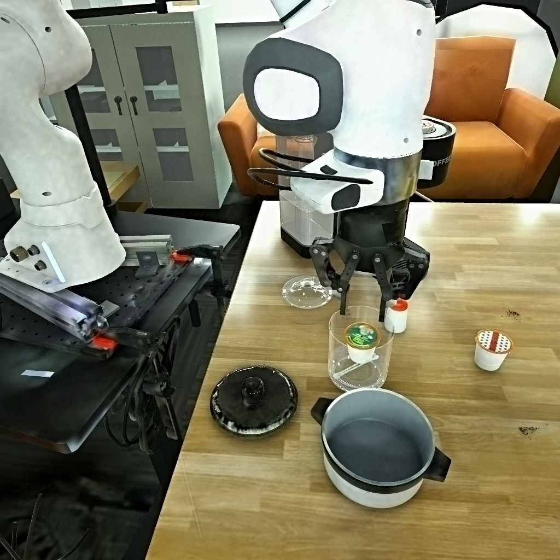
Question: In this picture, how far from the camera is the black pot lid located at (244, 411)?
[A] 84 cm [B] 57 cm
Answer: B

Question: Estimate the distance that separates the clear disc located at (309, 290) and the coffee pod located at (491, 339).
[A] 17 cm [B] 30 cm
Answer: B

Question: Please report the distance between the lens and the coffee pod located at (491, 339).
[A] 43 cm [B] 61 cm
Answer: B

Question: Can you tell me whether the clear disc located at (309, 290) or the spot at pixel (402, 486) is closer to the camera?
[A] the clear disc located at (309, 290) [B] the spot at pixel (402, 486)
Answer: B

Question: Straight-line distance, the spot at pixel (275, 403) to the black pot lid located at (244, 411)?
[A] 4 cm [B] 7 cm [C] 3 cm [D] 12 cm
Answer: A

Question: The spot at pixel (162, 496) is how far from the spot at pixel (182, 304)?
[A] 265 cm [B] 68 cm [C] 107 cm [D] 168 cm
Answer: B

